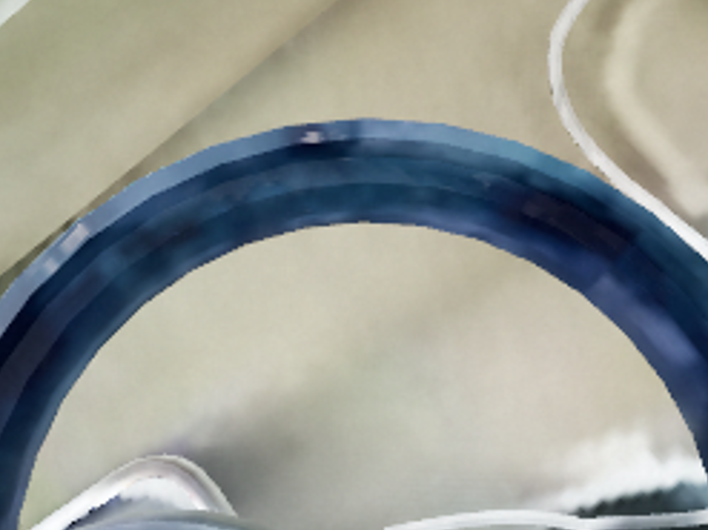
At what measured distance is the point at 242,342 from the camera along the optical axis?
190 mm

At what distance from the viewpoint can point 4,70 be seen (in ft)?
0.45

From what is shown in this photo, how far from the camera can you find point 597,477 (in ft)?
0.60

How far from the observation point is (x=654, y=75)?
195mm

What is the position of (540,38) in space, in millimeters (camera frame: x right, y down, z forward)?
(35, -42, 197)

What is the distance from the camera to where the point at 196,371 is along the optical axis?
189mm

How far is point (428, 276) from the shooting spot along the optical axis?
19.1 centimetres

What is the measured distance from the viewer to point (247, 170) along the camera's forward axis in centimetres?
7.3

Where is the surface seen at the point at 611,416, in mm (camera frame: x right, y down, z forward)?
(47, 28, 185)

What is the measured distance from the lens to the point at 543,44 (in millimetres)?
197

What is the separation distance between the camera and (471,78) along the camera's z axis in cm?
19.6

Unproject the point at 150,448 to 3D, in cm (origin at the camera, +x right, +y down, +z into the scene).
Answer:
(-3.7, 3.4, 18.7)
